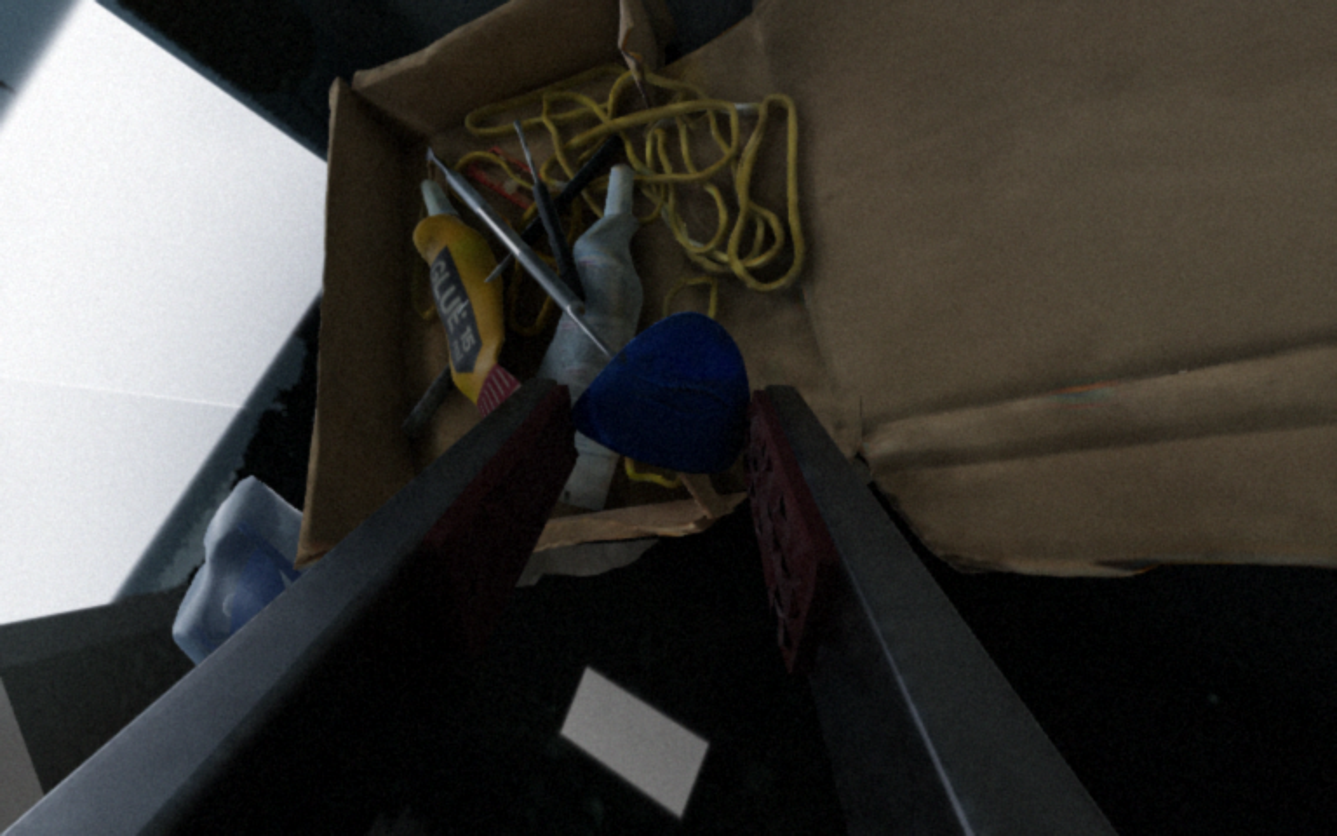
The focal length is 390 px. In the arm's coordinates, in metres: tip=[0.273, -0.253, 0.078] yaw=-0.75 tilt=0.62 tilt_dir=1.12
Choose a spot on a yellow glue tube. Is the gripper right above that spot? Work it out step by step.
Yellow glue tube: at (474, 343)
Going straight down, the gripper lands at: (703, 445)
Gap right in the picture ~ -0.068 m
Gap up in the picture ~ 0.028 m
Picture right, in the arm's axes = (cos(yaw), sin(yaw)) = (cos(-0.75), sin(-0.75)) = (0.732, -0.682)
Picture up, in the arm's axes = (-sin(yaw), cos(yaw)) = (0.682, 0.732)
Move = gap right * picture right + gap up * picture up = -0.068 * (0.732, -0.682) + 0.028 * (0.682, 0.732) = (-0.031, 0.067) m
New position = tip + move = (0.273, -0.253) + (-0.031, 0.067) = (0.242, -0.186) m
Length of the move = sqrt((-0.031)**2 + 0.067**2) = 0.074 m
Lined up (within 0.02 m)? 0.074 >= 0.02, so no
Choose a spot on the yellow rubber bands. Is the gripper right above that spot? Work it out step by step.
Yellow rubber bands: at (744, 215)
Going straight down, the gripper lands at: (703, 445)
Gap right in the picture ~ 0.012 m
Gap up in the picture ~ 0.070 m
Picture right, in the arm's axes = (cos(yaw), sin(yaw)) = (cos(-0.75), sin(-0.75)) = (0.732, -0.682)
Picture up, in the arm's axes = (-sin(yaw), cos(yaw)) = (0.682, 0.732)
Move = gap right * picture right + gap up * picture up = 0.012 * (0.732, -0.682) + 0.070 * (0.682, 0.732) = (0.057, 0.043) m
New position = tip + move = (0.273, -0.253) + (0.057, 0.043) = (0.330, -0.210) m
Length of the move = sqrt(0.057**2 + 0.043**2) = 0.071 m
Lined up (within 0.02 m)? 0.071 >= 0.02, so no
